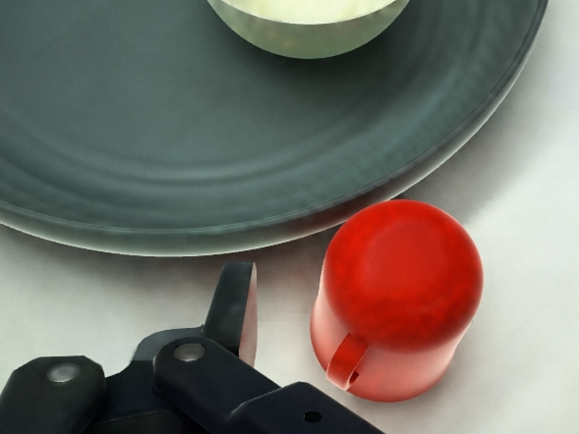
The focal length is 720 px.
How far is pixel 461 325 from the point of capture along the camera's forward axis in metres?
0.170

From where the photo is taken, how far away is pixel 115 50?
0.856ft

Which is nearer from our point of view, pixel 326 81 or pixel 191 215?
pixel 191 215

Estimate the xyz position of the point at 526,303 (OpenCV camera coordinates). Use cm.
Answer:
(7.4, 2.7, 22.5)

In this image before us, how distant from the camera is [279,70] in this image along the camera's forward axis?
0.257 m

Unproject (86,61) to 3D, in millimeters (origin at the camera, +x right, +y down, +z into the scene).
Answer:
(-73, -56, 259)

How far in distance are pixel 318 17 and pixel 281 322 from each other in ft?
0.370

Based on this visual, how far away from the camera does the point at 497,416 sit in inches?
8.28

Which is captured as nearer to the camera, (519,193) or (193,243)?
(193,243)

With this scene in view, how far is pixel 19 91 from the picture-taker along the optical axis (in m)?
0.254

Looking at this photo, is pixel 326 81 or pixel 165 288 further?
pixel 326 81

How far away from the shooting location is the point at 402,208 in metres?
0.176

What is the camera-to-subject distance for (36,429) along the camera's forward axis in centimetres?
9.6

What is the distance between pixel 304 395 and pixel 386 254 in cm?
7.8

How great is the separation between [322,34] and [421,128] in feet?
0.158

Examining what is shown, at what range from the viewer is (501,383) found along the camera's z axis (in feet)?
0.704

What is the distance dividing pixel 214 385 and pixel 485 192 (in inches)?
6.34
